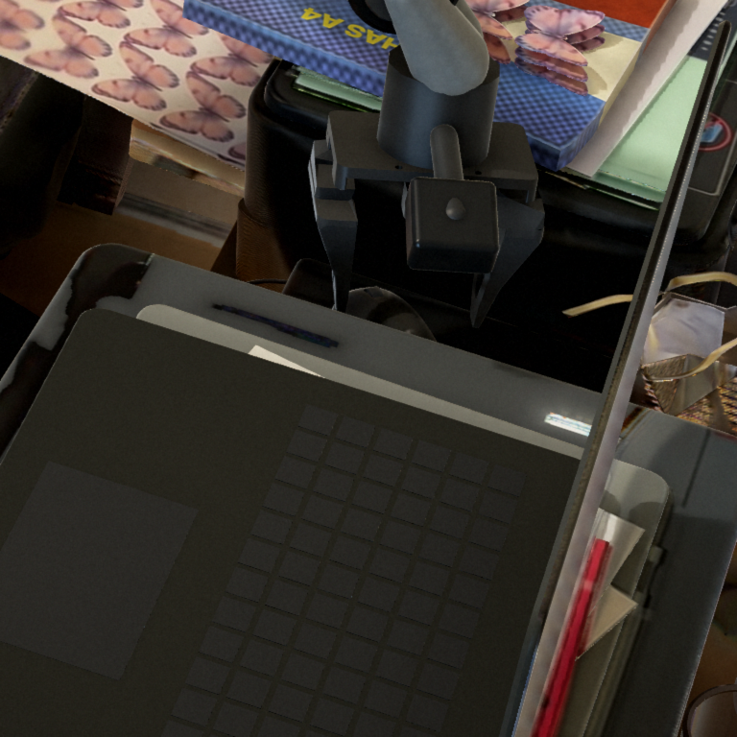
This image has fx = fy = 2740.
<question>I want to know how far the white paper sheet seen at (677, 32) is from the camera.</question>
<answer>1.6m</answer>
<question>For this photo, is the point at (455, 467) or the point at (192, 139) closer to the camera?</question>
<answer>the point at (455, 467)</answer>
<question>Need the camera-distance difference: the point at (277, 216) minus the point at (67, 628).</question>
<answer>0.4m</answer>
